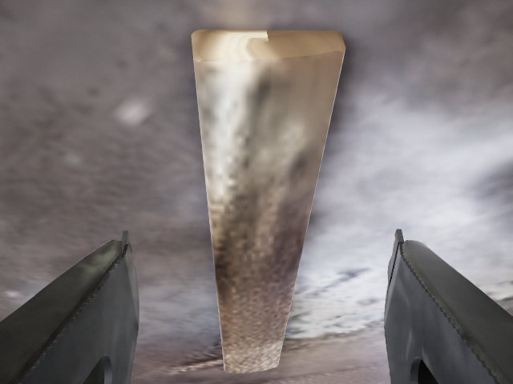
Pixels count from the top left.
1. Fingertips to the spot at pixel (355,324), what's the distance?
about 5.5 cm
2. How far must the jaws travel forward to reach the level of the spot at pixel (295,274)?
about 0.8 cm
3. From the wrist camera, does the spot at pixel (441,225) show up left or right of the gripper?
right
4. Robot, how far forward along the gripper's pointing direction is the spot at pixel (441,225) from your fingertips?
about 0.7 cm
